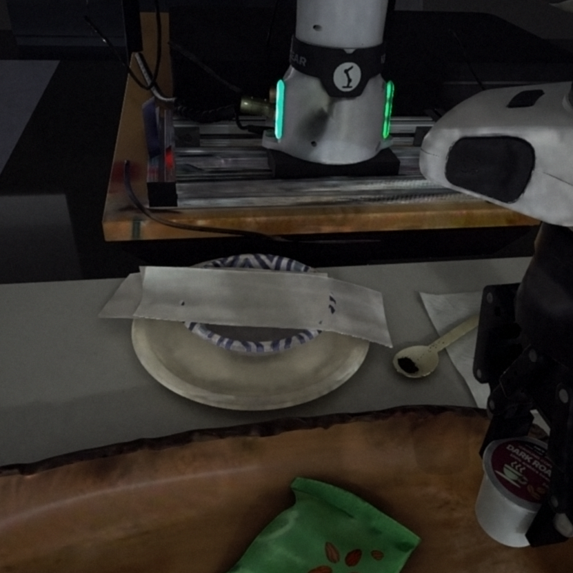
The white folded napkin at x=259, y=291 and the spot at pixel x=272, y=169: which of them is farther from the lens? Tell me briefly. The spot at pixel x=272, y=169 is further.
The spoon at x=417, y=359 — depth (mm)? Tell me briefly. Approximately 533 millimeters.
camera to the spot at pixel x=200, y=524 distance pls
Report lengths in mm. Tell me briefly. Looks like 369 millimeters.
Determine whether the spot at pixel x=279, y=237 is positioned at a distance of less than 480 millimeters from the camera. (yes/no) no
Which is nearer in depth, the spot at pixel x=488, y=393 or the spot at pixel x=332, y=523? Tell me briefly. The spot at pixel x=332, y=523, I think.
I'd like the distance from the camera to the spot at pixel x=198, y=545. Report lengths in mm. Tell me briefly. About 357 millimeters from the camera.
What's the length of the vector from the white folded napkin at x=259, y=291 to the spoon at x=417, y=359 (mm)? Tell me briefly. Best guess: 161 millimeters.
